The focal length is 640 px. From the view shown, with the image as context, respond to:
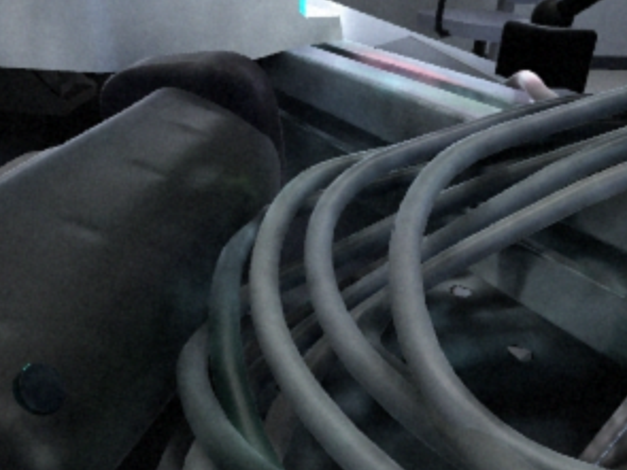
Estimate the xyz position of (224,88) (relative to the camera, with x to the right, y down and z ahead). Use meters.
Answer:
(-0.020, -0.033, 0.144)

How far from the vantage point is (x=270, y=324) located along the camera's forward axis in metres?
0.088

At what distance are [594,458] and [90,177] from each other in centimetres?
8.9

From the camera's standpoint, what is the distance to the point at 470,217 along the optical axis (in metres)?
0.116

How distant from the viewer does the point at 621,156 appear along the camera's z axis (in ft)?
0.363

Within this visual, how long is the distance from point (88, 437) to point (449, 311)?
0.315 feet

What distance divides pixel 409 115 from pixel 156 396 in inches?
4.43

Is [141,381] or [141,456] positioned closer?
[141,381]

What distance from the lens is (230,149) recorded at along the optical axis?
13.0 cm

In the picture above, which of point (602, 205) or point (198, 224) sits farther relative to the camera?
point (602, 205)

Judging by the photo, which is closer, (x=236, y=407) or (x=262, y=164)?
(x=236, y=407)

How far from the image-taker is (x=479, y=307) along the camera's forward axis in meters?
0.153

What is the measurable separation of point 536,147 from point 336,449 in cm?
8.8

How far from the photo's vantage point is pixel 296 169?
22.8cm

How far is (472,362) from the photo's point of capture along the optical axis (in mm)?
133

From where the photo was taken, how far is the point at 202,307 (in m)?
0.100

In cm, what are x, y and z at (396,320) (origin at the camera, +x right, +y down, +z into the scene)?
(1.0, 1.1, 8.1)
